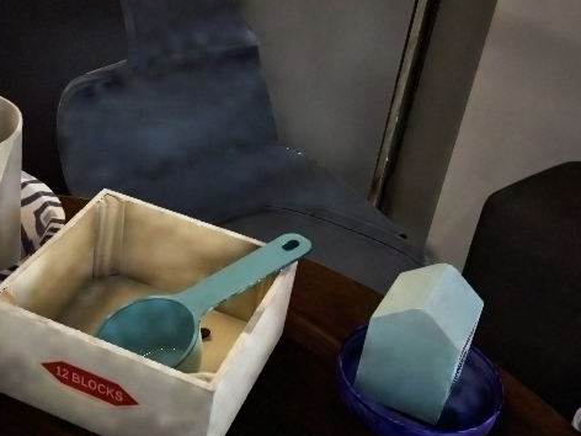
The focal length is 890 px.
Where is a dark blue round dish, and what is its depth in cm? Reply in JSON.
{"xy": [481, 383], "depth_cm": 53.5}
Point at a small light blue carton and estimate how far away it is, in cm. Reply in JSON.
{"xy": [405, 331], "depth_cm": 48.2}
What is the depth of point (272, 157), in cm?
192.7
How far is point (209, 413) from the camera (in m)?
0.428
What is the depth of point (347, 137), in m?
2.042
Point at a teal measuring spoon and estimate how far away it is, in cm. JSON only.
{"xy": [158, 339], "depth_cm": 51.4}
